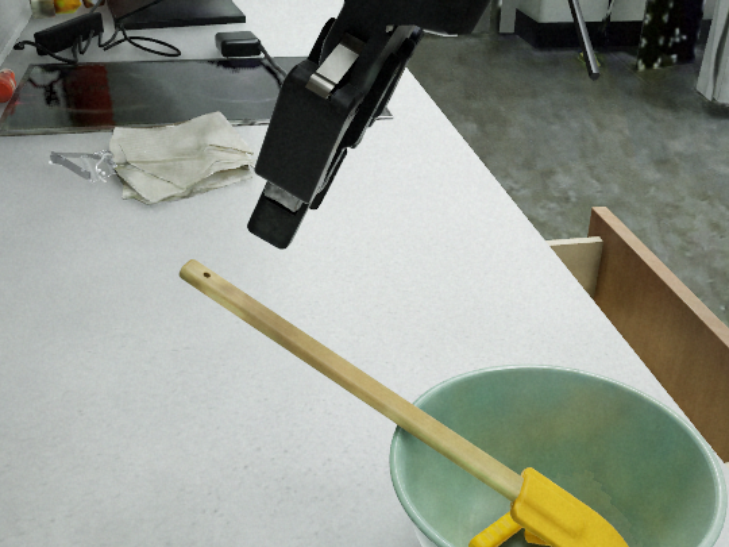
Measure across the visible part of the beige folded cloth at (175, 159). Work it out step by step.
True size ≈ 14.9 cm
Endpoints: (114, 169), (249, 148)
Size in pixels = √((249 − 114)² + (169 − 148)²) = 137 px
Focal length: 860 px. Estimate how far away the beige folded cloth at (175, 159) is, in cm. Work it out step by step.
Distance = focal length × true size / size in pixels = 860 × 14.9 / 137 = 93.5 cm
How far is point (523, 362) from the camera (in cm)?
66.3
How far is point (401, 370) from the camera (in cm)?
64.8
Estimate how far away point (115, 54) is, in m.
1.359
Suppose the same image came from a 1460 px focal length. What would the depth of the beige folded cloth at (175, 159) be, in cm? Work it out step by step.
Distance = focal length × true size / size in pixels = 1460 × 14.9 / 137 = 158.8 cm
